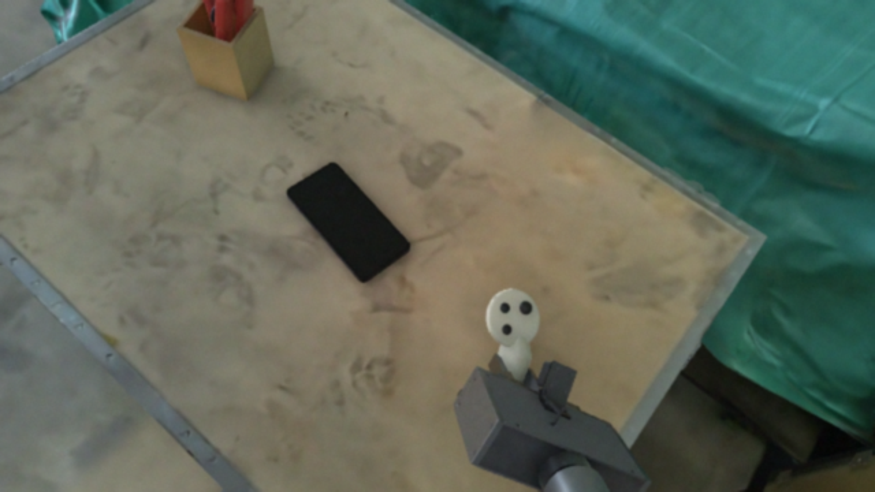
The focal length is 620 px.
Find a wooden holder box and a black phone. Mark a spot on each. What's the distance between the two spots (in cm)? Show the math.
Wooden holder box: at (227, 60), depth ~ 79.9 cm
Black phone: at (331, 197), depth ~ 78.8 cm
Gap across the image ~ 22.2 cm
Depth gap = 79.9 - 78.8 = 1.1 cm
Straight-line distance = sqrt(gap across the image**2 + depth gap**2) = sqrt(22.2**2 + 1.1**2) = 22.2 cm
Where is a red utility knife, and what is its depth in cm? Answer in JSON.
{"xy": [224, 23], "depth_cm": 76.0}
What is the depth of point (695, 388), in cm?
148.1
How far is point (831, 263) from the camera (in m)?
0.878
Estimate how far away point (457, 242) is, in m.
0.783
